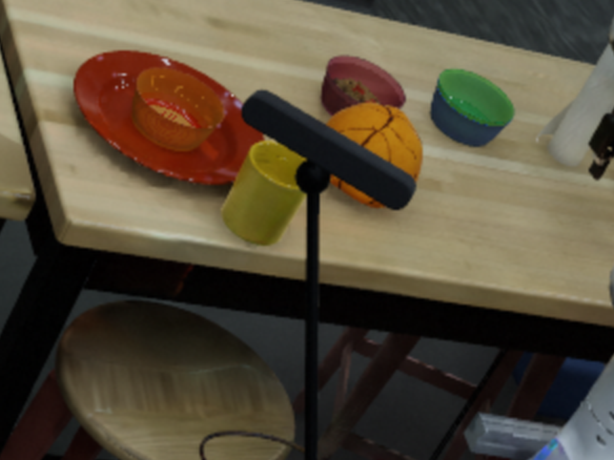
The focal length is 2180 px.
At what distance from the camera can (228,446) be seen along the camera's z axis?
9.324 ft

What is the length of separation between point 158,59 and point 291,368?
1.423m

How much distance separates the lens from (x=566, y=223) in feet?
9.847

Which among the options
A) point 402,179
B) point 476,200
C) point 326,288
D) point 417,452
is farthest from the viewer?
point 417,452

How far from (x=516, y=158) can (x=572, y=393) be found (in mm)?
1367

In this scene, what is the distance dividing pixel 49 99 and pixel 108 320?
1.227 ft

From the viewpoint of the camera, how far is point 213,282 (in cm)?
268.5

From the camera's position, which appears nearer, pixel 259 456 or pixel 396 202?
pixel 396 202

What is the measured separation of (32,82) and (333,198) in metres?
0.410

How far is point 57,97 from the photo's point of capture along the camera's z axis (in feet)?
8.884

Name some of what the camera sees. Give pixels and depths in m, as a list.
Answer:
- orange bowl (171, 122): 2.676 m
- blue bowl (465, 127): 3.019 m

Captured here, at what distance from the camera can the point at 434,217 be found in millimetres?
2867

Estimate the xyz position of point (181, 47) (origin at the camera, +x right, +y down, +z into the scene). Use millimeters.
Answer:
(-168, -246, 2927)

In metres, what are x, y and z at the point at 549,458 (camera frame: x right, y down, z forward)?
(0.283, 0.267, 2.545)

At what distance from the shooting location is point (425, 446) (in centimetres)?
415.2

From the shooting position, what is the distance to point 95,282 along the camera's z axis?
2630 millimetres

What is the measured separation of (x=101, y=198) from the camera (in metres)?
2.584

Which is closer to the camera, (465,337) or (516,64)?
(465,337)
